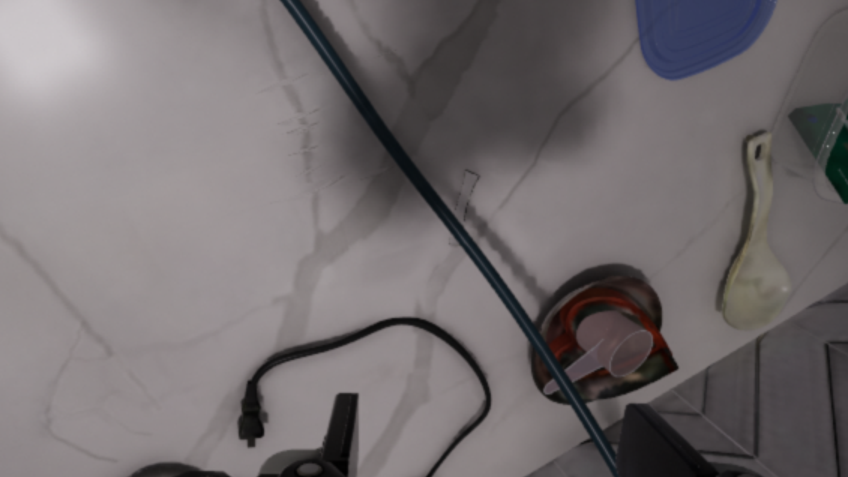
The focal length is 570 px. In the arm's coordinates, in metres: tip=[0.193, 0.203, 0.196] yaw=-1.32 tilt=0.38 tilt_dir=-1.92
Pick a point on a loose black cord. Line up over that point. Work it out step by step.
Loose black cord: at (252, 423)
Where the gripper would land: (315, 171)
Gap right in the picture: about -0.055 m
Gap up in the picture: about -0.190 m
Picture right, in the arm's axes = (cos(yaw), sin(yaw)) = (cos(-1.32), sin(-1.32)) = (0.248, -0.969)
Picture up, in the arm's axes = (-sin(yaw), cos(yaw)) = (0.969, 0.248)
Move = gap right * picture right + gap up * picture up = -0.055 * (0.248, -0.969) + (-0.190) * (0.969, 0.248) = (-0.198, 0.006) m
Goal = tip + move = (0.193, 0.203) + (-0.198, 0.006) = (-0.005, 0.209) m
Length of the move = sqrt((-0.198)^2 + 0.006^2) = 0.198 m
Lined up to begin with (within 0.02 m)? 0.198 >= 0.02, so no
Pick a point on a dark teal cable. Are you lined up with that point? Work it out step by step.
Dark teal cable: at (584, 414)
Where the gripper would land: (315, 171)
Gap right in the picture: about 0.141 m
Gap up in the picture: about -0.120 m
Picture right, in the arm's axes = (cos(yaw), sin(yaw)) = (cos(-1.32), sin(-1.32)) = (0.248, -0.969)
Picture up, in the arm's axes = (-sin(yaw), cos(yaw)) = (0.969, 0.248)
Move = gap right * picture right + gap up * picture up = 0.141 * (0.248, -0.969) + (-0.120) * (0.969, 0.248) = (-0.081, -0.166) m
Goal = tip + move = (0.193, 0.203) + (-0.081, -0.166) = (0.112, 0.037) m
Length of the move = sqrt((-0.081)^2 + (-0.166)^2) = 0.185 m
Lined up (within 0.02 m)? 0.185 >= 0.02, so no
